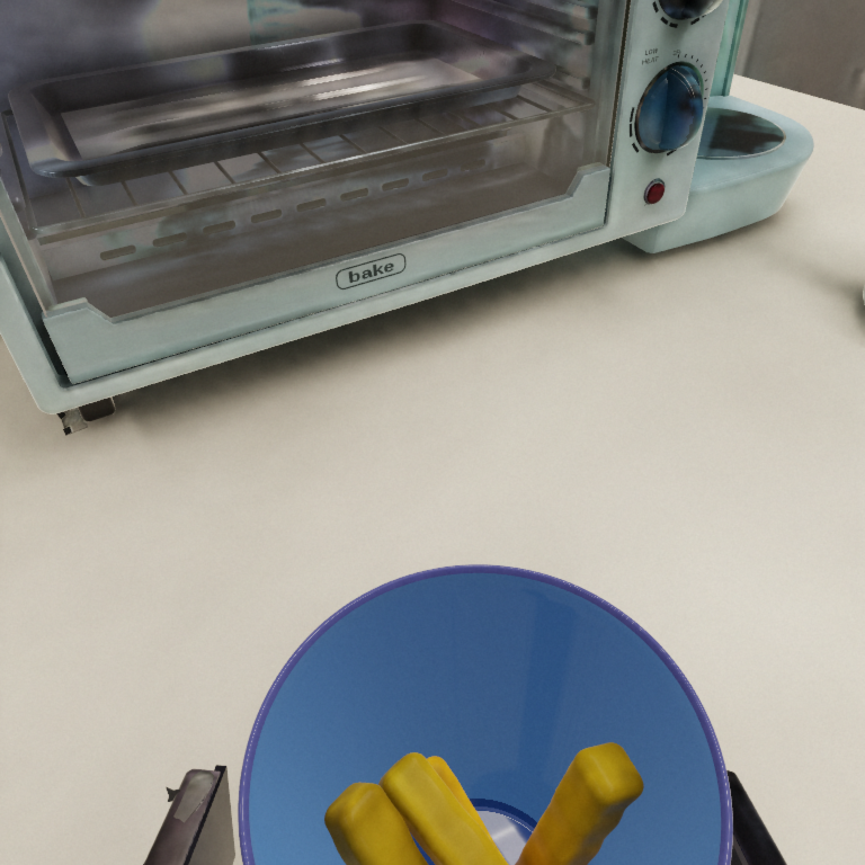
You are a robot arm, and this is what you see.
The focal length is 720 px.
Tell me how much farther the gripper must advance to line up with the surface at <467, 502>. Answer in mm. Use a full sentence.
The remaining forward travel before the fingers are even with the surface at <467, 502> is 128 millimeters.
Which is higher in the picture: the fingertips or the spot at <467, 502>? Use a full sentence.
The spot at <467, 502> is higher in the picture.
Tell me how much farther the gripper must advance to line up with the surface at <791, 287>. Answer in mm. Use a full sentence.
The remaining forward travel before the fingers are even with the surface at <791, 287> is 258 millimeters.
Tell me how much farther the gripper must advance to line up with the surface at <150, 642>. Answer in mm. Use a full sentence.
The remaining forward travel before the fingers are even with the surface at <150, 642> is 78 millimeters.
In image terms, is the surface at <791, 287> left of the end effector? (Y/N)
N
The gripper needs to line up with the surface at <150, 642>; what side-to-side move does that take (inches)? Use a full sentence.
The arm's lateral step to align the jaws with the surface at <150, 642> is 4 inches to the left.
